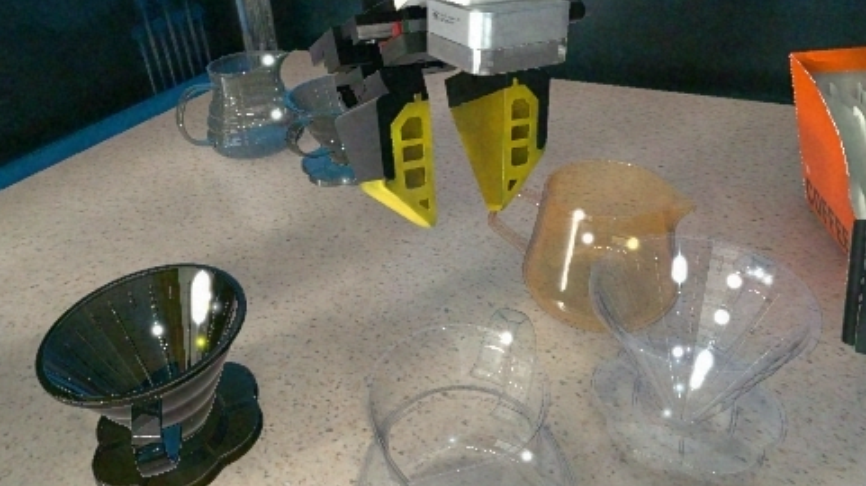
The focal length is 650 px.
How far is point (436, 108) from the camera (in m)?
0.776
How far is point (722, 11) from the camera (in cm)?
71.2
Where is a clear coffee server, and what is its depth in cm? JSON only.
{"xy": [467, 393], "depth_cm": 32.8}
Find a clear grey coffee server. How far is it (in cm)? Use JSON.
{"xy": [260, 126], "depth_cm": 68.0}
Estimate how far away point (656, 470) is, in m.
0.331
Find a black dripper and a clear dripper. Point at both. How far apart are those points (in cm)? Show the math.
Black dripper: at (146, 377), depth ≈ 37.9 cm
Clear dripper: at (708, 360), depth ≈ 35.8 cm
Gap across the image ≈ 31.9 cm
Depth gap = 37.9 − 35.8 = 2.1 cm
Straight-line distance = √(gap across the image² + depth gap²) = √(31.9² + 2.1²) = 32.0 cm
